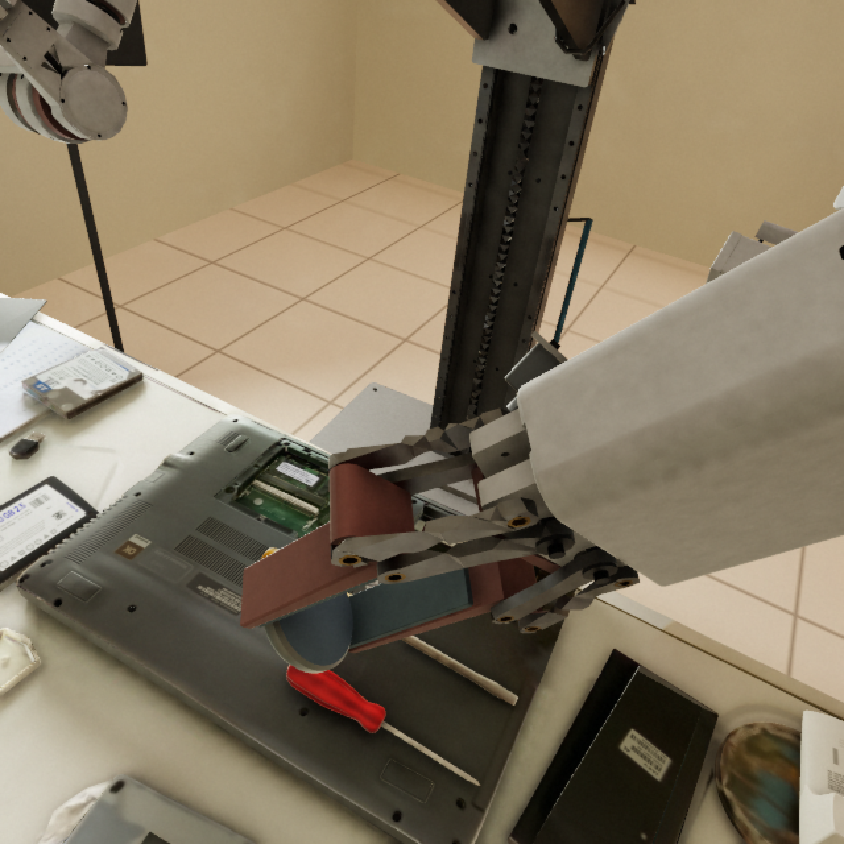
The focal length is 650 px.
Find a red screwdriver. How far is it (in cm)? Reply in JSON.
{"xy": [315, 683], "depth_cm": 42.8}
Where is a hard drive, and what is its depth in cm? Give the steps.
Position in the image: (78, 375)
Edge pixels: (41, 401), (128, 363)
Size in pixels = sqrt((128 - 41)**2 + (401 - 363)**2) = 95 px
Physical size ~ 9.9 cm
Distance from the camera = focal length * physical size / size in pixels = 650 * 9.9 / 95 = 67.7 cm
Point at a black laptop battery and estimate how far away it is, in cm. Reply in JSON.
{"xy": [582, 793], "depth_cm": 41.7}
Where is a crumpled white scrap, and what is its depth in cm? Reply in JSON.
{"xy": [61, 818], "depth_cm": 39.0}
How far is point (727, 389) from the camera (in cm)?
13.0
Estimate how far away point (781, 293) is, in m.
0.130
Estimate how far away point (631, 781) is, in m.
0.427
